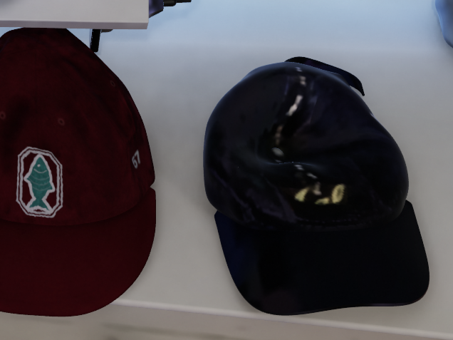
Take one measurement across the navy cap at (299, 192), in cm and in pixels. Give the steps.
Actual size ≈ 16.4 cm
Edges: (216, 211), (406, 168)
Size in the image = √((406 − 216)² + (211 − 168)²) = 195 px
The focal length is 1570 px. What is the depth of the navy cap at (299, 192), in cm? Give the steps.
Depth = focal length × actual size ÷ size in the image = 1570 × 16.4 ÷ 195 = 132.0 cm
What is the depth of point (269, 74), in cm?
133.2
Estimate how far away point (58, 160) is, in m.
1.27
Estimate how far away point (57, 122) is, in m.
1.27
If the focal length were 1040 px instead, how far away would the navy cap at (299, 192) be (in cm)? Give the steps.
Depth = focal length × actual size ÷ size in the image = 1040 × 16.4 ÷ 195 = 87.5 cm
